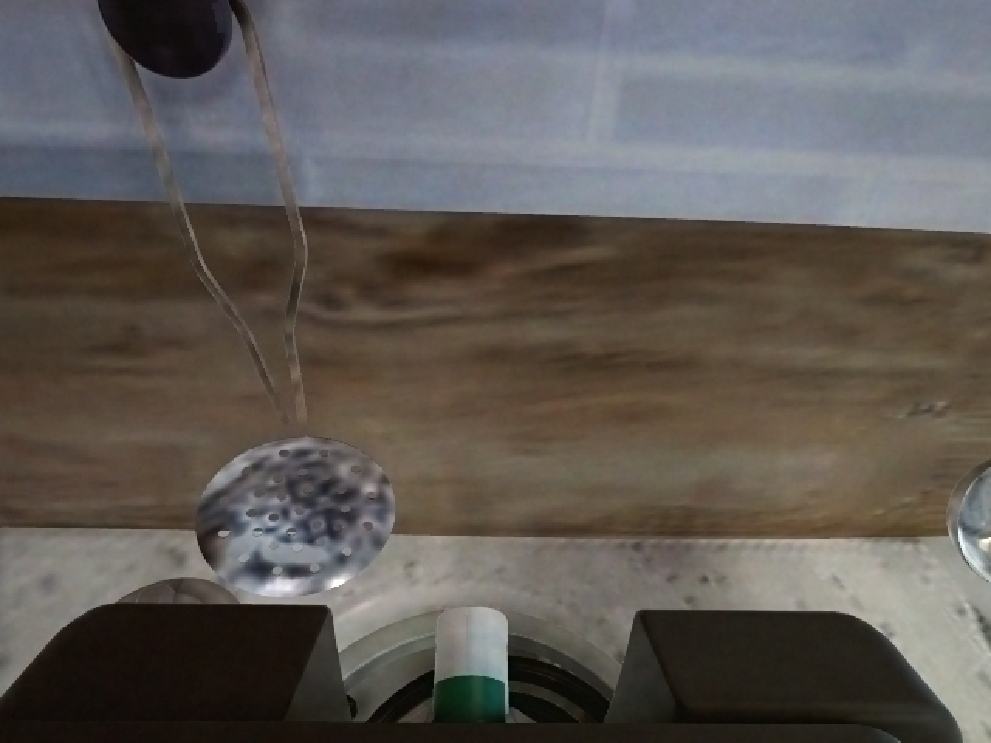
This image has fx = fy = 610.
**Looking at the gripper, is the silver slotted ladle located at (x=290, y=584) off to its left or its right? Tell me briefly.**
Left.

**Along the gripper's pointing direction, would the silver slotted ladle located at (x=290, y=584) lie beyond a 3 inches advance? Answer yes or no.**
no

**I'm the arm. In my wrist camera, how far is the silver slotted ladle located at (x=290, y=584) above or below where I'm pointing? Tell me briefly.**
Should be 0.6 inches up.

